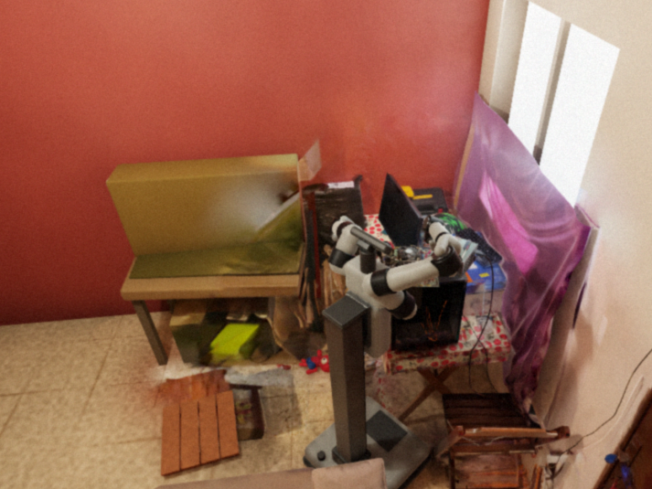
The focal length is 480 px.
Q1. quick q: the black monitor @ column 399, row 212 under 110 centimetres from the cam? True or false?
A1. False

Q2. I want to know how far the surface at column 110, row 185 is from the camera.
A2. ~275 centimetres

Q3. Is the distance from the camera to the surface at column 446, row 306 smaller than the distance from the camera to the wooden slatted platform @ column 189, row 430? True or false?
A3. True

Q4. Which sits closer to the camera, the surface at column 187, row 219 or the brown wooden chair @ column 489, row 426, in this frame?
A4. The brown wooden chair @ column 489, row 426

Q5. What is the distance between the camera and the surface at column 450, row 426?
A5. ~223 centimetres

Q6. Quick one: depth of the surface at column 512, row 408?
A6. ~224 centimetres

